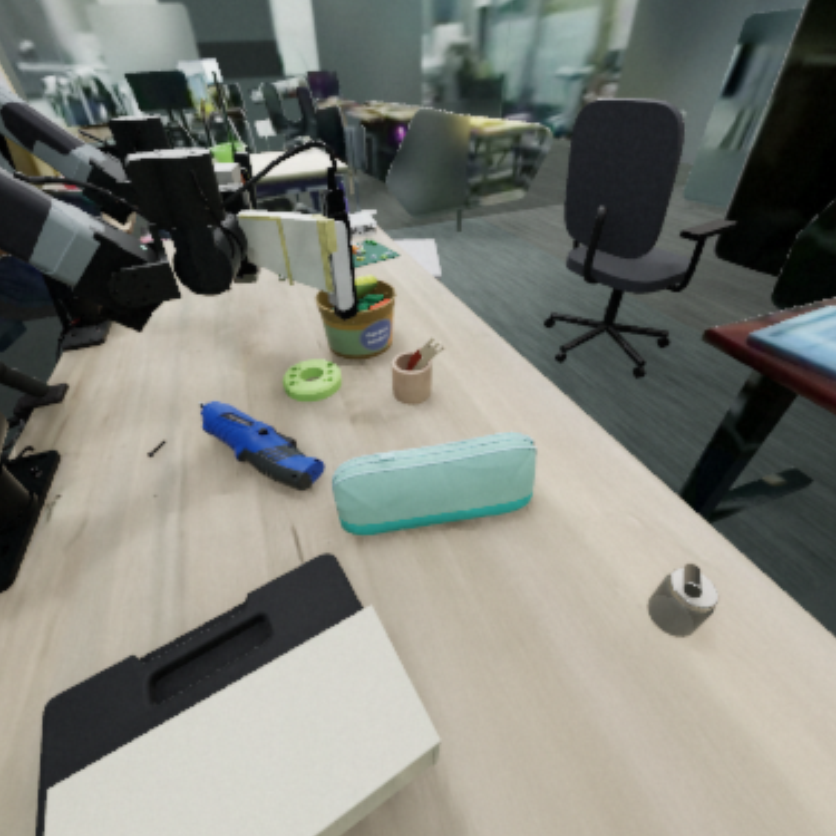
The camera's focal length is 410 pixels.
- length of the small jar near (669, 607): 0.060 m.
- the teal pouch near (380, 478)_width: 0.086 m.
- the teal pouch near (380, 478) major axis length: 0.209 m.
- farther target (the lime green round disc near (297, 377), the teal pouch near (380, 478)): The lime green round disc.
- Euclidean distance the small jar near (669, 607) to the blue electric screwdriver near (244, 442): 0.461 m.
